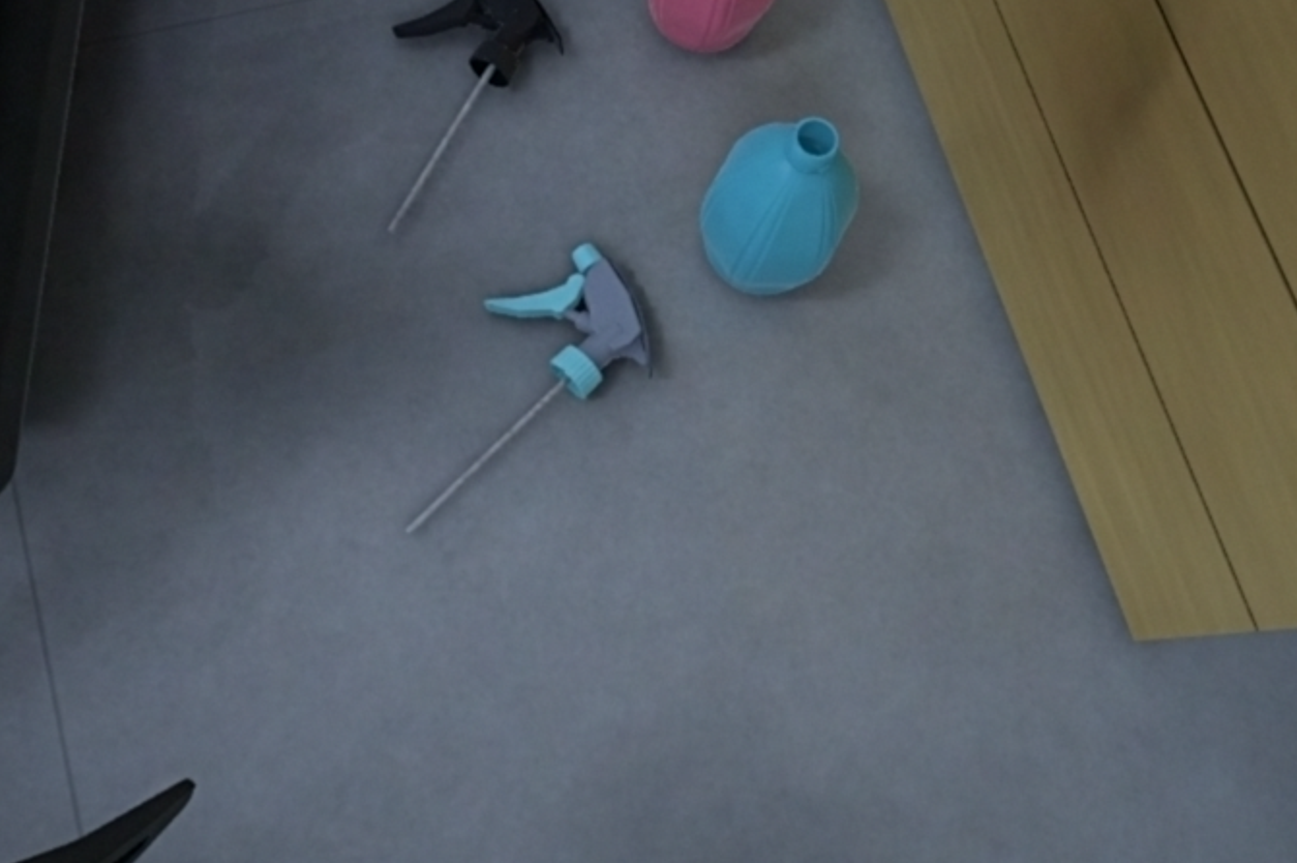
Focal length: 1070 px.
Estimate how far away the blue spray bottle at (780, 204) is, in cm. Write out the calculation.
Real span: about 7.6 cm
Opposite edges: (720, 172), (841, 236)
Span in pixels = sqrt((841 - 720)^2 + (236 - 172)^2) = 137 px
Distance from the camera = focal length * real span / span in pixels = 1070 * 7.6 / 137 = 59.4 cm
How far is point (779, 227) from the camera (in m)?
0.571
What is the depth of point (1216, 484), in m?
0.529
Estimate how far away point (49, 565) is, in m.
0.567
